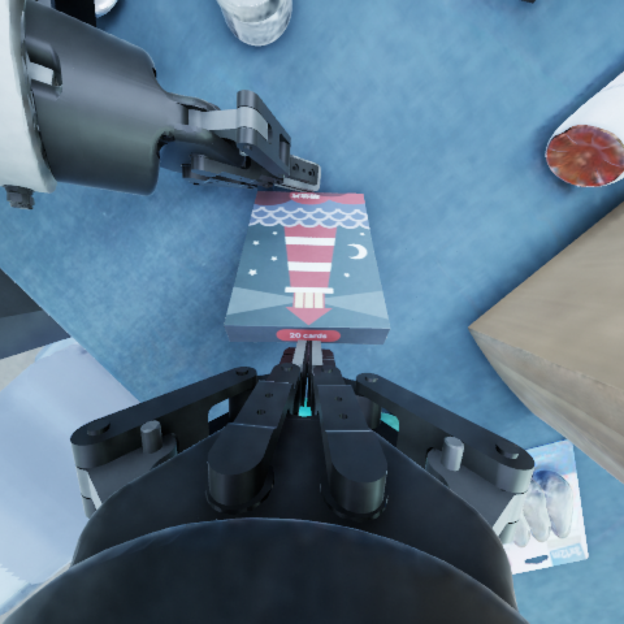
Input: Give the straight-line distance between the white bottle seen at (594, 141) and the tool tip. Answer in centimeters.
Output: About 26 cm.
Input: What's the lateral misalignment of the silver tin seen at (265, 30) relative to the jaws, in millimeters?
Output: Looks like 37 mm to the left.
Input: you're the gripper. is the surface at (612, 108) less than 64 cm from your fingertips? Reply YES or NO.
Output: YES.
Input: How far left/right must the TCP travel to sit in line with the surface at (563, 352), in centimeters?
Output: It's 16 cm to the right.
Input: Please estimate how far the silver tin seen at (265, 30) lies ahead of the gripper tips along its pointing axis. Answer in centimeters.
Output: Roughly 11 cm ahead of the tips.
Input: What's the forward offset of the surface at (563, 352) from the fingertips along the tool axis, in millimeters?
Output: 18 mm more.
